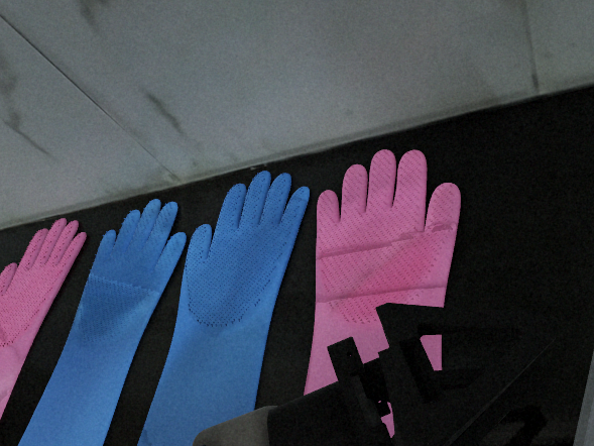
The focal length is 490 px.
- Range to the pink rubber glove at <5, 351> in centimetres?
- The range from the camera to the pink rubber glove at <5, 351> is 67.2 cm.
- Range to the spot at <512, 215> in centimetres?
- The range from the camera to the spot at <512, 215> is 40.6 cm.
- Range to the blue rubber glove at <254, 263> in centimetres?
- The range from the camera to the blue rubber glove at <254, 263> is 52.4 cm.
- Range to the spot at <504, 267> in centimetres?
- The range from the camera to the spot at <504, 267> is 38.1 cm.
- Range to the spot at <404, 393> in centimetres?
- The range from the camera to the spot at <404, 393> is 19.3 cm.
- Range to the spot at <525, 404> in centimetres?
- The range from the camera to the spot at <525, 404> is 31.2 cm.
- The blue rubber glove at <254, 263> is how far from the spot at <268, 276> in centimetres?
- The Euclidean distance from the spot at <268, 276> to the blue rubber glove at <254, 263> measures 2.8 cm.
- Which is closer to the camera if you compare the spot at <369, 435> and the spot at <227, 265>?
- Depth-wise, of the spot at <369, 435> and the spot at <227, 265>, the nearer is the spot at <369, 435>.
